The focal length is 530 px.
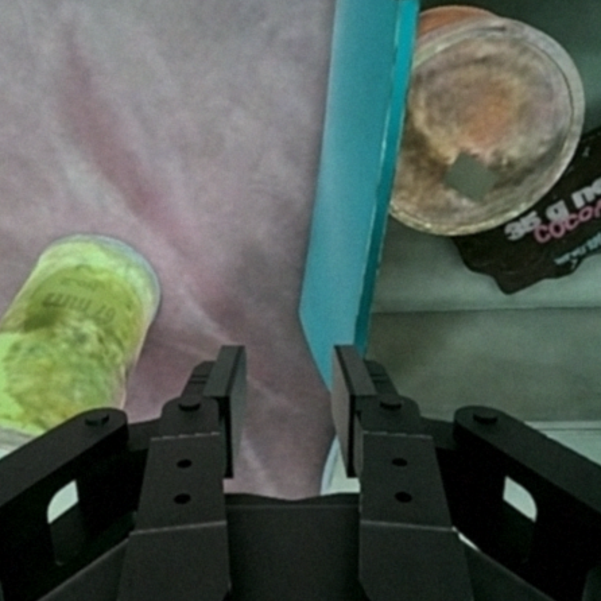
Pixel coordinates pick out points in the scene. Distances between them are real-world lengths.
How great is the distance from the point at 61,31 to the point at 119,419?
216mm

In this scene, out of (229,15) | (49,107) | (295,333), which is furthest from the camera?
(295,333)

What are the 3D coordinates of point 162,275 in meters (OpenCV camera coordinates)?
(-0.087, -0.016, 0.328)

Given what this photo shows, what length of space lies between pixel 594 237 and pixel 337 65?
179 millimetres

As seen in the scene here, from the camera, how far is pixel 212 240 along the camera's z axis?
314mm

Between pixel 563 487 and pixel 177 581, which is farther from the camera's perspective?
pixel 563 487

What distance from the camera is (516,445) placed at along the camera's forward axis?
100mm

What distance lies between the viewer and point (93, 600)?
65mm

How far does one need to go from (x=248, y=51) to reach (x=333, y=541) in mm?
235

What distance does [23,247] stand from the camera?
12.33 inches

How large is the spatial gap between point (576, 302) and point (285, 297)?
187 mm

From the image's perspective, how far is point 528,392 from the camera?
289 millimetres

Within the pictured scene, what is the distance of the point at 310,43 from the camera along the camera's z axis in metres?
0.250

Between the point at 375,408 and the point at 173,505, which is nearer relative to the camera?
the point at 173,505

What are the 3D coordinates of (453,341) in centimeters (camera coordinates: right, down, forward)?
(9.3, 2.5, 32.4)

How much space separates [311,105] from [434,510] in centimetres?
23.3

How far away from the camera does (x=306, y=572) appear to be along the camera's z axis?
0.231 ft

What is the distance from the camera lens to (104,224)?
305mm

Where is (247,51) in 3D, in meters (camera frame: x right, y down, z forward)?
(-0.026, -0.119, 0.252)

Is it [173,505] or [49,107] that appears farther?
[49,107]

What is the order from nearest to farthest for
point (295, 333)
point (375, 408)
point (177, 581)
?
point (177, 581) → point (375, 408) → point (295, 333)

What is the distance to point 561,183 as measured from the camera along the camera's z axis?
272 millimetres

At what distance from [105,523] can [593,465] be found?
0.305 ft
